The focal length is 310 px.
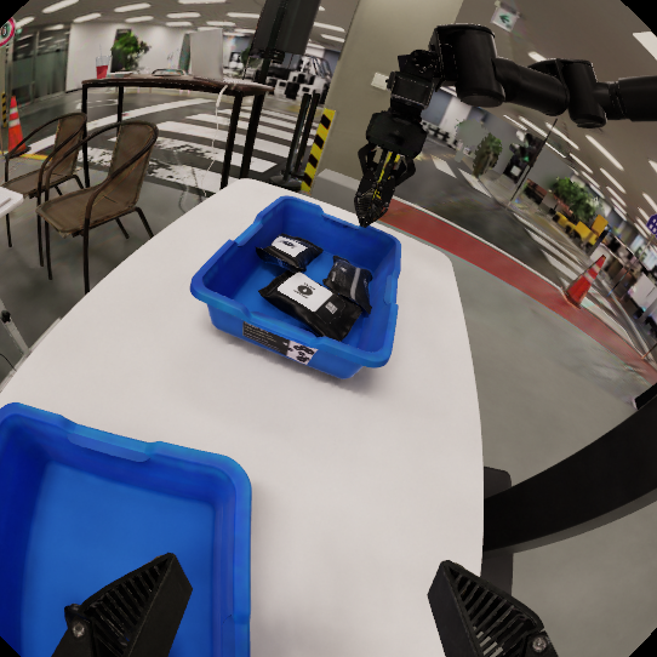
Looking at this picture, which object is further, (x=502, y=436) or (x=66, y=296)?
(x=502, y=436)

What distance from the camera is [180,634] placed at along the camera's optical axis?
0.461ft

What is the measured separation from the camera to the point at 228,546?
0.172 metres

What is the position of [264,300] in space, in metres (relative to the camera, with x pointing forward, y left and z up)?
(0.434, 0.092, 0.041)

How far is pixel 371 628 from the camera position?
0.615ft

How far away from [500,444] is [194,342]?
1.564 meters

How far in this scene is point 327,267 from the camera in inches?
21.14

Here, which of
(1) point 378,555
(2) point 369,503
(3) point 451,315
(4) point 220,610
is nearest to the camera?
(4) point 220,610

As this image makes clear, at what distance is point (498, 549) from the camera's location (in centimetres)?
51.6

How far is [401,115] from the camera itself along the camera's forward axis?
0.333 meters

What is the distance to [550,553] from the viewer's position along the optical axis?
3.112ft

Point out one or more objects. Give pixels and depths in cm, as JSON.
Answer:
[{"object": "chair", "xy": [135, 137], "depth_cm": 104.1}, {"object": "black packet", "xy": [343, 285], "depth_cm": 45.3}, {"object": "table", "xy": [132, 81], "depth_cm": 94.8}]

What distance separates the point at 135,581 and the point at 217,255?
0.345m

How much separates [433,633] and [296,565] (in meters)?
0.170

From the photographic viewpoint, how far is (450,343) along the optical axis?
1.649 ft

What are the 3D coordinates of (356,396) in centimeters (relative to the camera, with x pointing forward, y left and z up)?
(37.2, -3.5, -8.5)

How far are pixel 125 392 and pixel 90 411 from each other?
1.87 inches

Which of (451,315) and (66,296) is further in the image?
(66,296)
